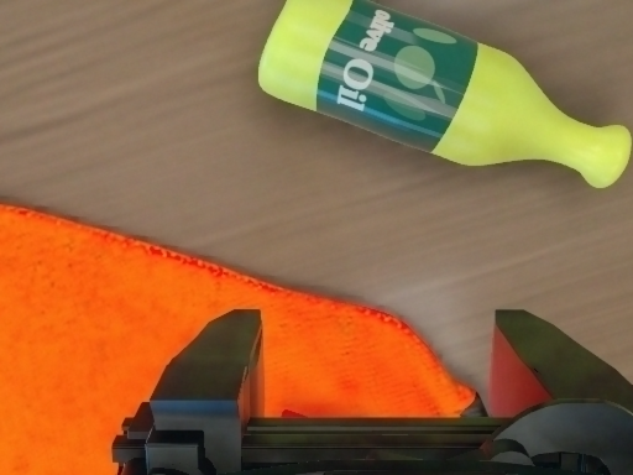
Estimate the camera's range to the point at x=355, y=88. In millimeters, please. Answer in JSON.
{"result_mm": 192}
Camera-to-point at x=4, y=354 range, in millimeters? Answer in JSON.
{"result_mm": 236}
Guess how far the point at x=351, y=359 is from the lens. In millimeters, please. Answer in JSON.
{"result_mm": 237}
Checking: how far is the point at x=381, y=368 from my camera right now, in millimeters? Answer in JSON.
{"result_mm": 238}
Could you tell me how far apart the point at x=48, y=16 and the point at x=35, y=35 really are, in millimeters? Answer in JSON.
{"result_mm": 7}
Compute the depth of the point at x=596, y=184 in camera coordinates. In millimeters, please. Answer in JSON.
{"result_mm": 210}
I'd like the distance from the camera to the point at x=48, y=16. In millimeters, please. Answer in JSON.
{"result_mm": 220}
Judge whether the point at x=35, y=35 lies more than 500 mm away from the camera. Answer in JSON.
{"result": false}
